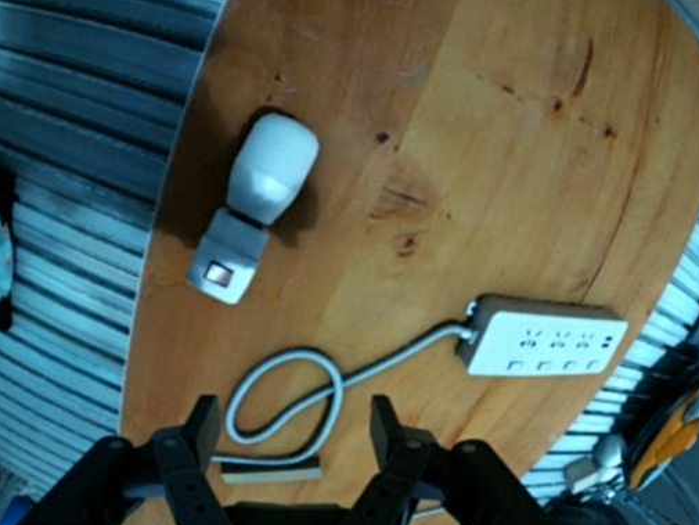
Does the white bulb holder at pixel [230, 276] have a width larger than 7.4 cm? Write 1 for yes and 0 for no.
0
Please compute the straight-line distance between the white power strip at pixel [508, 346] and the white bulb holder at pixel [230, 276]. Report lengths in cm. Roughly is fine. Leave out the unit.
26
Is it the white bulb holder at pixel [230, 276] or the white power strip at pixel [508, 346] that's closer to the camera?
white bulb holder
